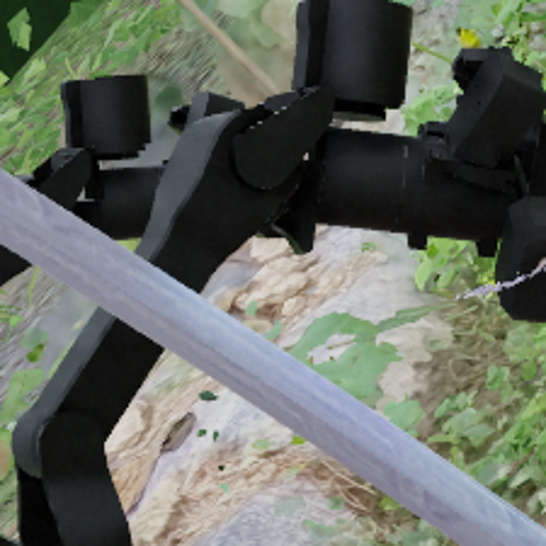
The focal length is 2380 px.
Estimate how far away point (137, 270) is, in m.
1.170
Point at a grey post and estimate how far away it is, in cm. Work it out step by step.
Position in the image: (433, 501)
Edges: (252, 403), (286, 352)
Apparent size = √((286 - 252)² + (403 - 352)²) = 61 px
Physical size ≈ 3.0 cm
Depth = focal length × physical size / apparent size = 2380 × 3.0 / 61 = 117.0 cm
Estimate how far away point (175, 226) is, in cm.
129.9
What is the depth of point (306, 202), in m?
1.347
